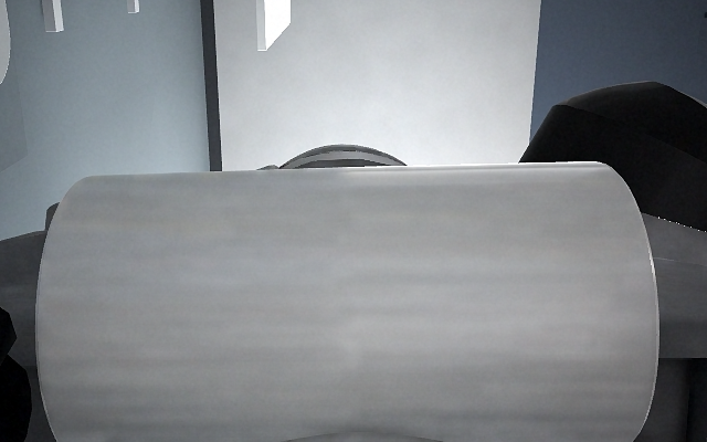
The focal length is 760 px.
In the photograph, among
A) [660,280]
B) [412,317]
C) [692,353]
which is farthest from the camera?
[660,280]

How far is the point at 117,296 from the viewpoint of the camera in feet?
0.251

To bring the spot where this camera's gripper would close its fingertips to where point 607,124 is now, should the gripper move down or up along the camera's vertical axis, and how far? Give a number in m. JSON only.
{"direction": "up", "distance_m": 0.049}

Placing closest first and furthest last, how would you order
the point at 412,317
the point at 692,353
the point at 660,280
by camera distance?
the point at 412,317 → the point at 692,353 → the point at 660,280

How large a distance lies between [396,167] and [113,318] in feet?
0.119

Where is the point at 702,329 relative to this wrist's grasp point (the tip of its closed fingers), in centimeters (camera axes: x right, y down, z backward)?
(6.1, 0.6, -5.6)

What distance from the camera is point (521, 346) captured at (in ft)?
0.251

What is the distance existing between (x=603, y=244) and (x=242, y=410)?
0.135 ft

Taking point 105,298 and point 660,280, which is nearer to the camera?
point 105,298

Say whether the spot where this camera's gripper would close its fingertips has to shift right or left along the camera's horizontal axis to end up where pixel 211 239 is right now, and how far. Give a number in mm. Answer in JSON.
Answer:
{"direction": "left", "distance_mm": 18}

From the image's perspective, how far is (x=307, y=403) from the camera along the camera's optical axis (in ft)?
0.255

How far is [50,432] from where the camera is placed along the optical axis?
5.76 inches

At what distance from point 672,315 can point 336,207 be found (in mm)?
90

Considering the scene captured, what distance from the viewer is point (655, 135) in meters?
0.263

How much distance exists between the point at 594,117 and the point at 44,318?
0.783 ft

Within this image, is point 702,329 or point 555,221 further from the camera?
point 702,329

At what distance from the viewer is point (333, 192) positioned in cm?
8.3

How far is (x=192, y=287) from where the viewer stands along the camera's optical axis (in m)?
0.077

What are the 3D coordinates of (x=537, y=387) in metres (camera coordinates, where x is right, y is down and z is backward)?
(0.019, 0.017, -0.078)

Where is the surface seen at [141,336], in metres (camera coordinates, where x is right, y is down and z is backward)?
(-0.021, 0.012, -0.076)

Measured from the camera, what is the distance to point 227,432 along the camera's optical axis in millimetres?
80

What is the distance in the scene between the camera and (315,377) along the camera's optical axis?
77mm

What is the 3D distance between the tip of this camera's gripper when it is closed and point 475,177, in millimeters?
22

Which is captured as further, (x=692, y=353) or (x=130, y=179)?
(x=692, y=353)

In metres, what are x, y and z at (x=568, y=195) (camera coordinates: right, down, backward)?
(0.023, -0.003, -0.082)

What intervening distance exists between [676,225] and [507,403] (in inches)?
8.20

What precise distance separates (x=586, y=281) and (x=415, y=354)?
0.019m
